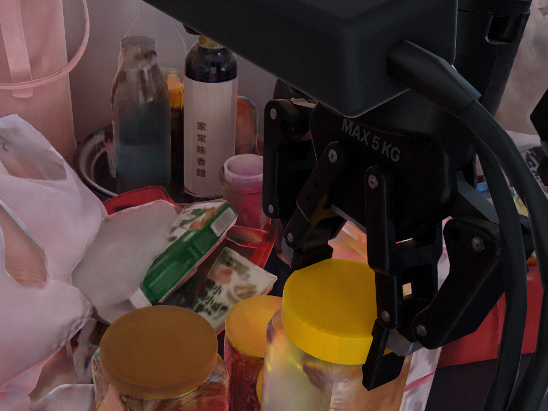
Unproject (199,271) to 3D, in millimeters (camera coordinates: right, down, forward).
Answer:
(-80, 72, 694)

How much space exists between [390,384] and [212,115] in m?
0.494

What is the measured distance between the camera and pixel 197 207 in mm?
624

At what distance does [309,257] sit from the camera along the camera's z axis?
1.033ft

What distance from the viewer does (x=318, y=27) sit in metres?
0.139

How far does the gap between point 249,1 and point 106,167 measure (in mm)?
754

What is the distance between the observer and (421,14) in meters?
0.142

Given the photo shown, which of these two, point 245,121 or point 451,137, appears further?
point 245,121

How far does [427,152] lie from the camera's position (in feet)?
0.772

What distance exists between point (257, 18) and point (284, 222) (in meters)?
0.171

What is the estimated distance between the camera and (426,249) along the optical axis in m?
0.266

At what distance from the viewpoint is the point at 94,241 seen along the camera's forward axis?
22.53 inches

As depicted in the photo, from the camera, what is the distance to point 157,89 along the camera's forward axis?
0.739 m

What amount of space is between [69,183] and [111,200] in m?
0.102

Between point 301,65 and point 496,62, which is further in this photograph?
point 496,62

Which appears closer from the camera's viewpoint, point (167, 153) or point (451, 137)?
point (451, 137)

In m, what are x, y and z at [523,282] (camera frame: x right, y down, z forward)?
(0.063, 0.020, 0.163)
